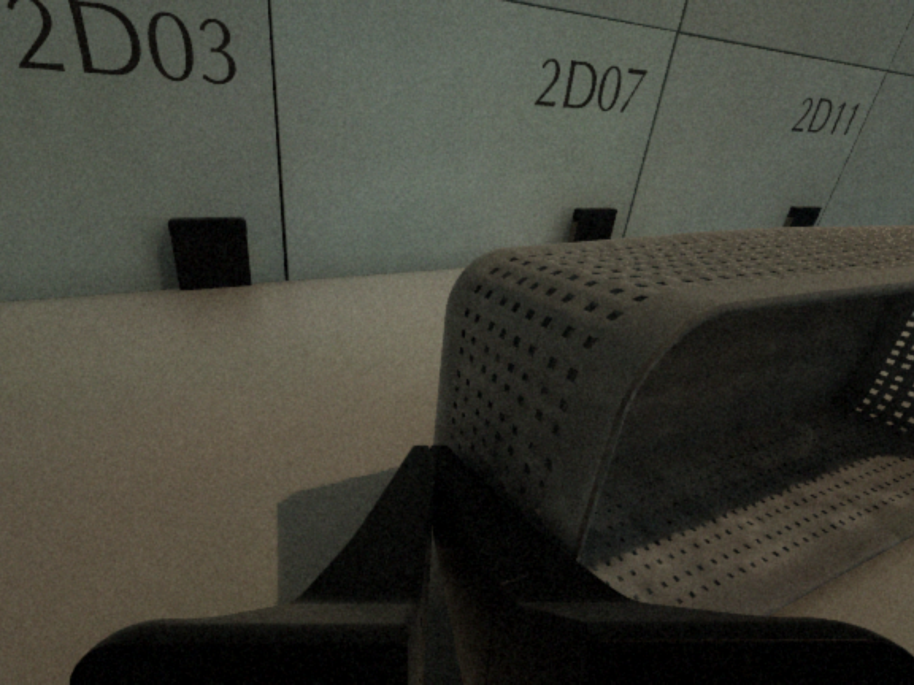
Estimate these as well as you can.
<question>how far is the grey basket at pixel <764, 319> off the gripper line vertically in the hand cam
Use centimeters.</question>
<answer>up 1.9</answer>
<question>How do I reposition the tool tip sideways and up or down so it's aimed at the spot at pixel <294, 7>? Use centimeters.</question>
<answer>left 7.7 and up 18.3</answer>
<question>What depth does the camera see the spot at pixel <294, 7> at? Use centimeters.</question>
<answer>29.7</answer>
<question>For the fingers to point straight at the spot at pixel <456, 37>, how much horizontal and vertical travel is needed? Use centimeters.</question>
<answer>right 4.0 and up 17.9</answer>
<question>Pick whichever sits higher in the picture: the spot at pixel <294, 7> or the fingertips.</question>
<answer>the spot at pixel <294, 7></answer>
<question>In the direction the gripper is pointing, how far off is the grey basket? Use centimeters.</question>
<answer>6.6</answer>
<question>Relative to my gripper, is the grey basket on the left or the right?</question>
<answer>right</answer>
